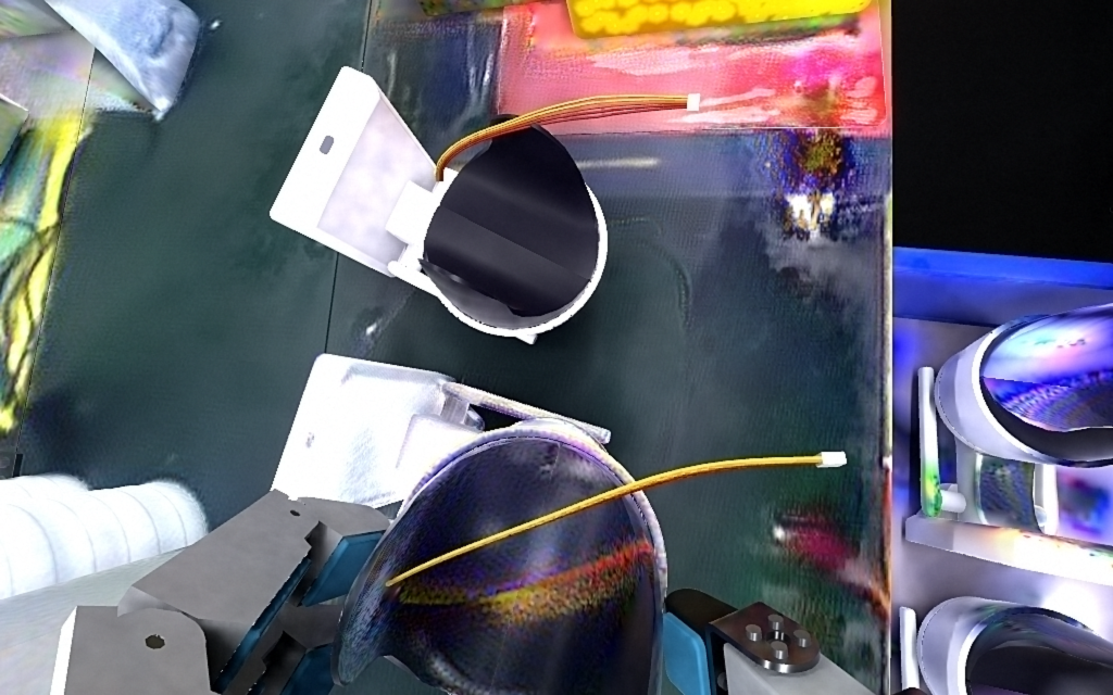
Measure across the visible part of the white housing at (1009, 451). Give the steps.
True span ≈ 18.0 cm
Opposite edges: (1009, 321), (1009, 565)
Apparent span = 565 − 321 = 244 px
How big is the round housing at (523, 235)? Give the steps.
True span ≈ 10.9 cm
Opposite edges: (449, 310), (582, 177)
Apparent span = √((582 − 449)² + (310 − 177)²) = 188 px
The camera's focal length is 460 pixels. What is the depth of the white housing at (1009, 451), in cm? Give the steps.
Distance from the camera = focal length × true span / apparent span = 460 × 18.0 / 244 = 33.9 cm
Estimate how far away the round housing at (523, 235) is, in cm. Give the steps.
Distance from the camera = focal length × true span / apparent span = 460 × 10.9 / 188 = 26.7 cm
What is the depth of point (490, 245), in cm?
27.3
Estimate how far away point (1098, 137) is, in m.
0.630
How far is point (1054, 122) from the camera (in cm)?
64.2
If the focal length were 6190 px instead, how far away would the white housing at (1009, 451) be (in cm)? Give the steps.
Distance from the camera = focal length × true span / apparent span = 6190 × 18.0 / 244 = 456.6 cm
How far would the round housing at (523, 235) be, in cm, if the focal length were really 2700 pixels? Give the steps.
Distance from the camera = focal length × true span / apparent span = 2700 × 10.9 / 188 = 156.5 cm
